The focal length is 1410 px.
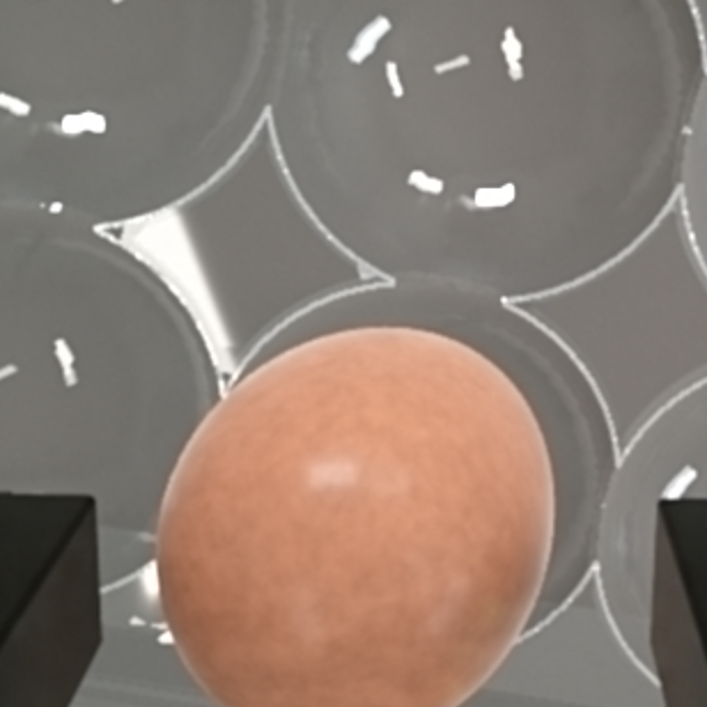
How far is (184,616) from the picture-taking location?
0.14 m

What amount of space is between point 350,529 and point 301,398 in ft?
0.05

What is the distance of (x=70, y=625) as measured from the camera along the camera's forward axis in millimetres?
152

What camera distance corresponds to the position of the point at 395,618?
134mm

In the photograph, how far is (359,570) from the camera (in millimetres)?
133

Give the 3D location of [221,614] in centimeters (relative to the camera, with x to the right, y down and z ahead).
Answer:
(-1.2, 2.4, 13.7)

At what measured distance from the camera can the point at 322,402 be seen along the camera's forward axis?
14.0 cm

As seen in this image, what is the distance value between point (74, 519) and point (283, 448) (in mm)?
29

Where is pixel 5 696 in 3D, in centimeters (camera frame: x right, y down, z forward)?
(-3.0, 3.0, 13.2)

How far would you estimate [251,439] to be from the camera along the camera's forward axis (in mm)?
140

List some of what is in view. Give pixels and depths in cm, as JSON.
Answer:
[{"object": "brown egg", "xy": [363, 453], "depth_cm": 13.6}]

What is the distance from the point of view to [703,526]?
147mm

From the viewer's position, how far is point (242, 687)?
0.459ft

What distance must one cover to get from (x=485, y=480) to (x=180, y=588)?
3.1 cm
